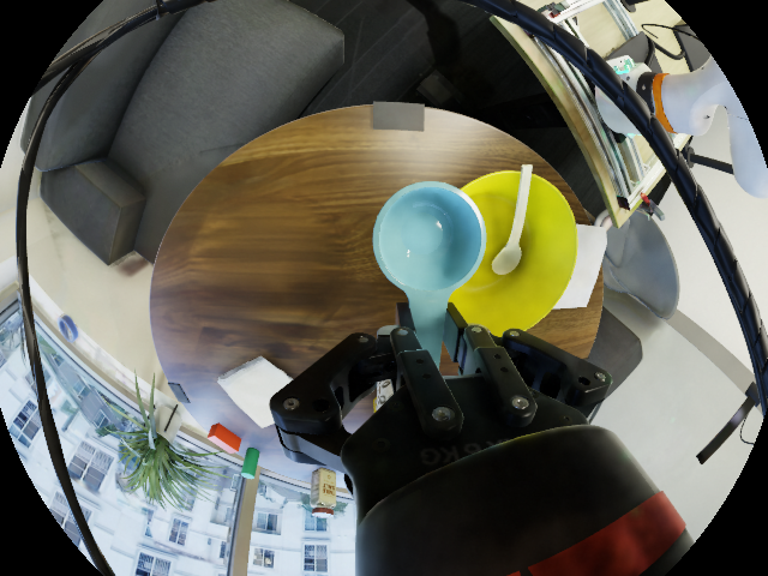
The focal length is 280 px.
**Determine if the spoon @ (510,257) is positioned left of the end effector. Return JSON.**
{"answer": false}

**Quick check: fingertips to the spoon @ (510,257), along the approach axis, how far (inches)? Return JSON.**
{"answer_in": 5.1}

